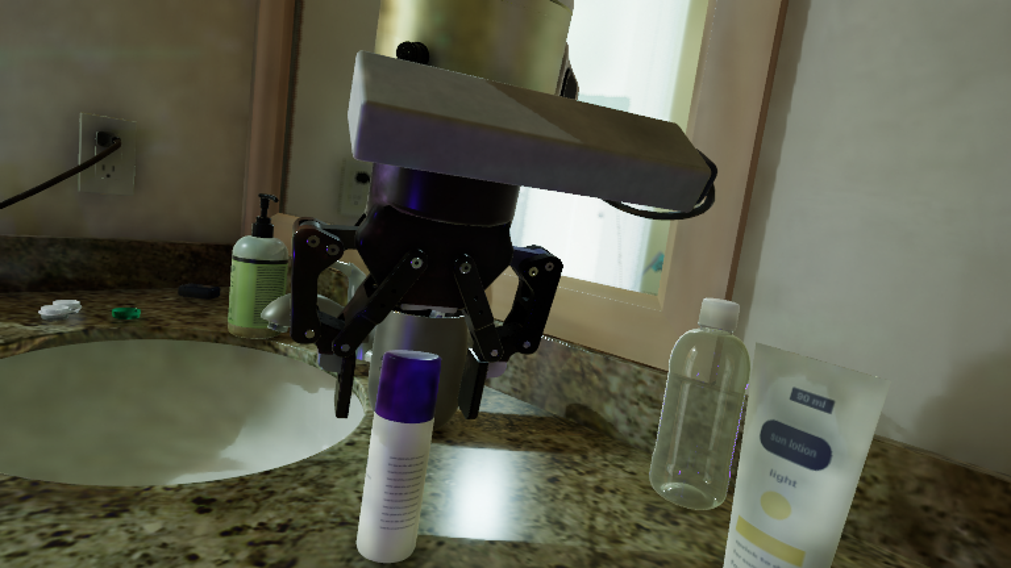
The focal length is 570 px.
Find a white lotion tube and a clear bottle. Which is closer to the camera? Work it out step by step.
White lotion tube: pixel (815, 491), depth ≈ 24.6 cm
Clear bottle: pixel (697, 391), depth ≈ 42.4 cm
Compare the depths: 24.6 < 42.4
Closer to the camera: white lotion tube
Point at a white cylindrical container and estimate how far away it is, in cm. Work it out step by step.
Position in the image: (406, 471)
Edges: (383, 562), (403, 423)
Span in pixels = √((403 - 383)² + (562 - 423)²) = 140 px
Actual span ≈ 8.2 cm
Depth = focal length × actual span / span in pixels = 570 × 8.2 / 140 = 33.4 cm
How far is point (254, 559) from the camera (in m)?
0.318
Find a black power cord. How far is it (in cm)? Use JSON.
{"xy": [107, 137], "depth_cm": 83.1}
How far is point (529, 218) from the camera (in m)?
0.640
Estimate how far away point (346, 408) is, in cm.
30.4
